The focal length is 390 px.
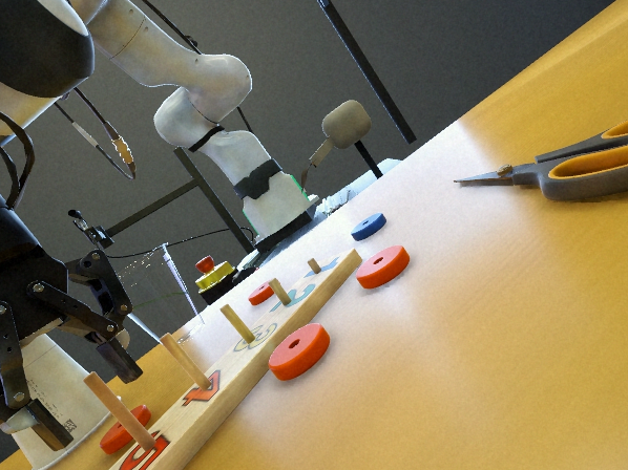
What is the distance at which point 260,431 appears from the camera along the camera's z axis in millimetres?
182

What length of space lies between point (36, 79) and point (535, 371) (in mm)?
370

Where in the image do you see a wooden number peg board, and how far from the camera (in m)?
(145, 458), 0.202 m

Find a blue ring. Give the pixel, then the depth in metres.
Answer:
(378, 219), 0.368 metres

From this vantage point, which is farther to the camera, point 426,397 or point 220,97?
point 220,97

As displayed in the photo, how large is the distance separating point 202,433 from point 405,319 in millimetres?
122

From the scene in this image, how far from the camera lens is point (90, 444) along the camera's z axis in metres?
0.336

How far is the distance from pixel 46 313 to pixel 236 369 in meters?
0.151

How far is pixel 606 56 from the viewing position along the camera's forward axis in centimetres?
42.6

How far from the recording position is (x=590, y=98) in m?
0.324

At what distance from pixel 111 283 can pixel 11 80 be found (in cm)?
17.0

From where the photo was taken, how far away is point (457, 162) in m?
0.420

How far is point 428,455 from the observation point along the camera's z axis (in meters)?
0.113

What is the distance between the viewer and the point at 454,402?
0.124 meters

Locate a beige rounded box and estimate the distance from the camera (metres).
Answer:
(338, 125), 0.826 metres

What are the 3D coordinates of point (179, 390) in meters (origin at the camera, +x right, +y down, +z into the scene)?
(-0.109, 0.125, 0.315)

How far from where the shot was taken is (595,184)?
0.561 feet

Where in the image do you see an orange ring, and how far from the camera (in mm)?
[399, 258], 243 mm

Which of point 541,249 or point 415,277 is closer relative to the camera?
point 541,249

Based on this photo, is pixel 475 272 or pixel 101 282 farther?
pixel 101 282

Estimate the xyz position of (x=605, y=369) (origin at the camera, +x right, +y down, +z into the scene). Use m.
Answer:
(0.077, 0.035, 0.102)
